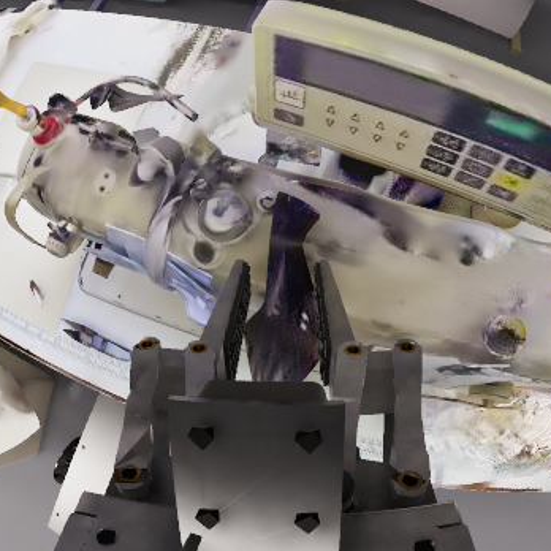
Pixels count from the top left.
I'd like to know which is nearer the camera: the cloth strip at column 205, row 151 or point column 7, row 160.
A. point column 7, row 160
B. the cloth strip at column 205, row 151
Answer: B
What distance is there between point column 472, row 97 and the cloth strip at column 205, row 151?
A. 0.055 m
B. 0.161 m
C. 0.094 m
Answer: B
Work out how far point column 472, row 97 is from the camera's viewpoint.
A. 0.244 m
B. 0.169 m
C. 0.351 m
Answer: B
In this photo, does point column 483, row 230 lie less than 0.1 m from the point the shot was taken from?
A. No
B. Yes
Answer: A
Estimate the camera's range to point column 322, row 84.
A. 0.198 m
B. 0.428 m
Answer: A
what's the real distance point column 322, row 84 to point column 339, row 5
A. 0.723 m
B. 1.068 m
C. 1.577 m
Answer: C
